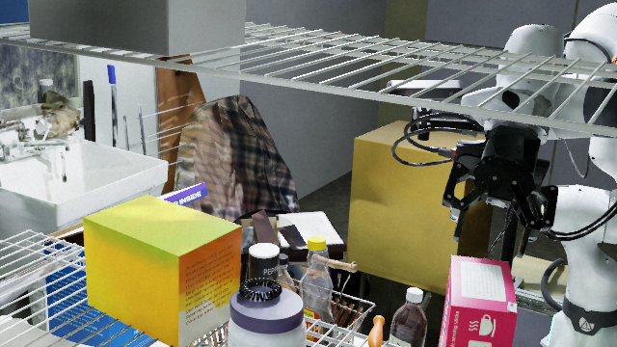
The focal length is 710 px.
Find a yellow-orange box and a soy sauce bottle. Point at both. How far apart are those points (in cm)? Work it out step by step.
Yellow-orange box: pixel (151, 238), depth: about 89.2 cm
Soy sauce bottle: pixel (408, 326), depth: about 131.8 cm
Gap across the image: about 43.0 cm
Depth gap = 131.8 - 89.2 = 42.6 cm
Straight-line distance = sqrt(gap across the image^2 + depth gap^2) = sqrt(43.0^2 + 42.6^2) = 60.5 cm
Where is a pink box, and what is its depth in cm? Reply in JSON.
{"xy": [470, 295], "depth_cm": 74.3}
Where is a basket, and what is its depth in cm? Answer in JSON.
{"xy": [345, 266], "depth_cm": 153.8}
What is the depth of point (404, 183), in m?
2.765
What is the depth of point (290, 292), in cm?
86.0
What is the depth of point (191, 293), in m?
0.885
